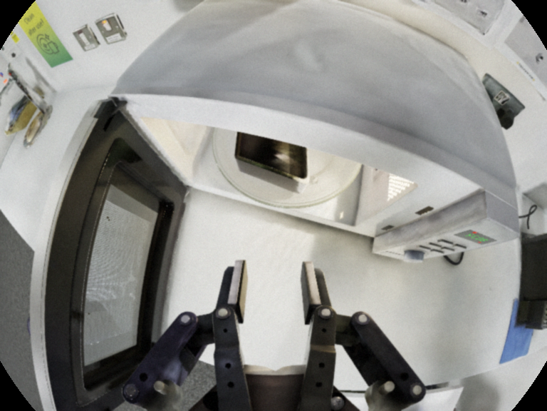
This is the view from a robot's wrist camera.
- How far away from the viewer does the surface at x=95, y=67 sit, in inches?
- Approximately 16.3 inches.
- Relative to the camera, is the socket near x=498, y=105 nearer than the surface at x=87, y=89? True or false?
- True
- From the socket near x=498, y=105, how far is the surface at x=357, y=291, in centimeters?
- That's roughly 48.4 centimeters.
